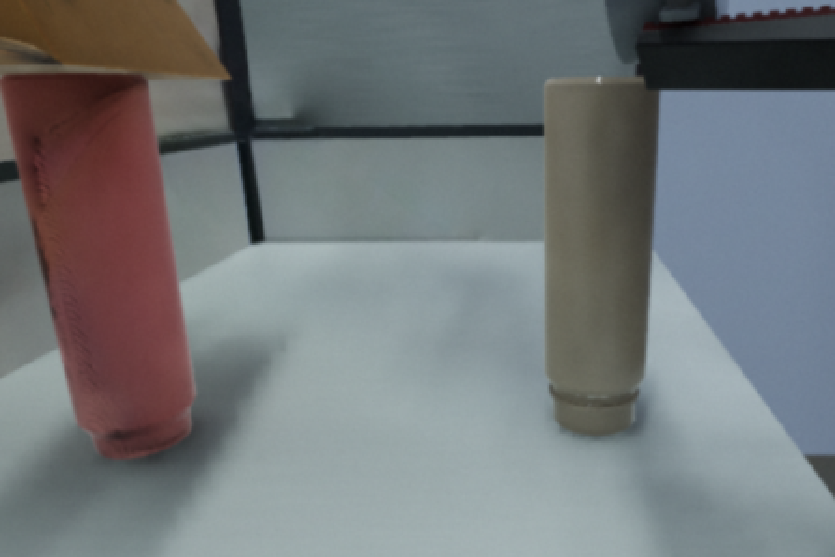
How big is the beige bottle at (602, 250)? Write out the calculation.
Actual size: about 18.3 cm
Endpoints: (602, 76), (602, 435)
Size in pixels = 435 - 76 = 359 px
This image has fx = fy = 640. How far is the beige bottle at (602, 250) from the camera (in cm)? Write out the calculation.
Distance = focal length * actual size / size in pixels = 640 * 18.3 / 359 = 32.6 cm
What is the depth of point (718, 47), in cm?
17.3
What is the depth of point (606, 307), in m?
0.32
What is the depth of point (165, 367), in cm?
33.2
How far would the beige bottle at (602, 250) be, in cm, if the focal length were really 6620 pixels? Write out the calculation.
Distance = focal length * actual size / size in pixels = 6620 * 18.3 / 359 = 337.5 cm
